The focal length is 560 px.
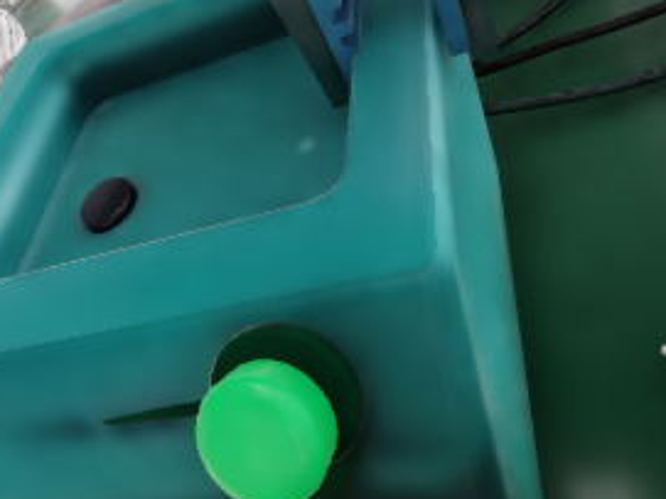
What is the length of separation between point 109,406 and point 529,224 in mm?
102

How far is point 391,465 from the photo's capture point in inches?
2.36

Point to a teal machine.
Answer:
(212, 392)

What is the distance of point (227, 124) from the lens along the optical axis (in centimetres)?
10.9

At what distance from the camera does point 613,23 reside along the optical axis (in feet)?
0.499

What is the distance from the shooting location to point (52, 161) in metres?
0.124

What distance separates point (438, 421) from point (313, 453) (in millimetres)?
14

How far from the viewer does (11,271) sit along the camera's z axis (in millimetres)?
108

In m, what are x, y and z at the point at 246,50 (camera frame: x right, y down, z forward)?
(-0.017, -0.041, 0.123)

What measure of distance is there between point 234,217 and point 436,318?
4.6 cm

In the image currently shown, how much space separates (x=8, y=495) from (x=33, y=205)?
0.194ft

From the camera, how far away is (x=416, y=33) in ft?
0.263

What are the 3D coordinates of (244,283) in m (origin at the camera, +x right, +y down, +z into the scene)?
(-0.010, 0.004, 0.064)

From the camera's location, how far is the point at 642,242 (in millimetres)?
118

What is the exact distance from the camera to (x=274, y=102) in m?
0.107
